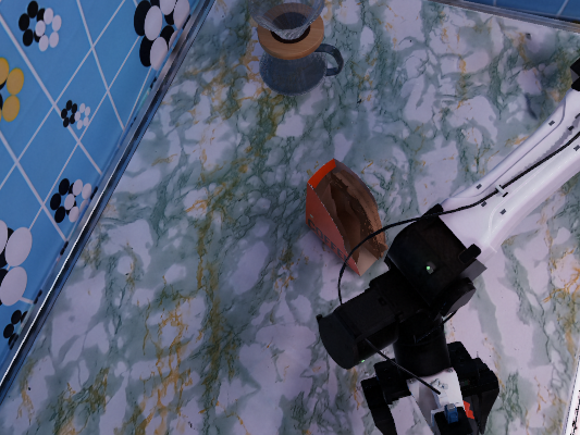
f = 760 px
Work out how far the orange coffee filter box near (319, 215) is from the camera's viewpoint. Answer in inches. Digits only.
40.4
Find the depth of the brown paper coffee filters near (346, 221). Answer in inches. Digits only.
40.5
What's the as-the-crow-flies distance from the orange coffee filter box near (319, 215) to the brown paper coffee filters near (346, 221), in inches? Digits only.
1.5
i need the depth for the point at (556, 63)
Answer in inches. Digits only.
46.8
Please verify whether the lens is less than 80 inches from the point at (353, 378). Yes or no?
yes
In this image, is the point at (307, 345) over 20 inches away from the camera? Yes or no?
yes
